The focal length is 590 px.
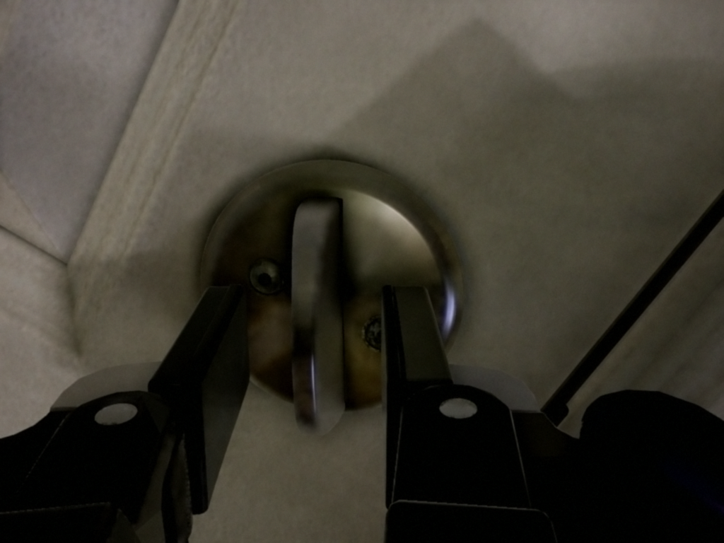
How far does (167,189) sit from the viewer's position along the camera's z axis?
0.462ft

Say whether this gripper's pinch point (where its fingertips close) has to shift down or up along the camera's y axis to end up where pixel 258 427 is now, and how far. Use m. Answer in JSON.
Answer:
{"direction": "down", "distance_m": 0.031}

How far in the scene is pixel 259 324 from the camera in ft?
0.45

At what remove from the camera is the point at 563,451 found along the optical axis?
2.64 inches

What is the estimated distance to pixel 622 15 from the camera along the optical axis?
118 millimetres

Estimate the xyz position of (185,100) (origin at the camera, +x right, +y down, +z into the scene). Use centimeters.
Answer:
(-4.1, -3.9, 13.7)

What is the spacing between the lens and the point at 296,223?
11.4cm

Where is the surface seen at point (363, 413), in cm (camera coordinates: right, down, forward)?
(0.0, 3.7, 15.3)

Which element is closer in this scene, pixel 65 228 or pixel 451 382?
pixel 451 382

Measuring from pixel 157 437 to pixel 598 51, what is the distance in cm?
11.0

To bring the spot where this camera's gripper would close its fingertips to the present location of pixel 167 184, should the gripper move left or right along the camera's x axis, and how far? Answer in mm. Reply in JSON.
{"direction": "left", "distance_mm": 38}

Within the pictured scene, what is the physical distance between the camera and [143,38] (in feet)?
0.46

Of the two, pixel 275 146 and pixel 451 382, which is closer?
pixel 451 382

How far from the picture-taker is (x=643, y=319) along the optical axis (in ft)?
0.45

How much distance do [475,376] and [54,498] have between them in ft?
0.17

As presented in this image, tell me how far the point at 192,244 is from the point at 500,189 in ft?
0.24

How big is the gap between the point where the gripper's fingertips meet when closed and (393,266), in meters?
0.03

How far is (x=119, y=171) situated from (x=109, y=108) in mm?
15

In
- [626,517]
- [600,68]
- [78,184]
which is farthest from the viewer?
[78,184]

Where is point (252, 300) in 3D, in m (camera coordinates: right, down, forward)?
(-0.025, 0.007, 0.135)

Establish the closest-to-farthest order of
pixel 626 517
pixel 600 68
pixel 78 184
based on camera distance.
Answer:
pixel 626 517 < pixel 600 68 < pixel 78 184

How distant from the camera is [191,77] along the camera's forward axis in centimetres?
13.5

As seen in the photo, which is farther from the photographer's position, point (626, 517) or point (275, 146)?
point (275, 146)

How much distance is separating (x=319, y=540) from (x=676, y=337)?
10.9 cm

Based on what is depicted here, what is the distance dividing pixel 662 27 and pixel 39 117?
0.459 feet

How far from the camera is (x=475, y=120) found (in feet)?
0.42

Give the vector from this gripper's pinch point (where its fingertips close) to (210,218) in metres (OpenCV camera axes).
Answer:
(-0.028, -0.023, 0.030)
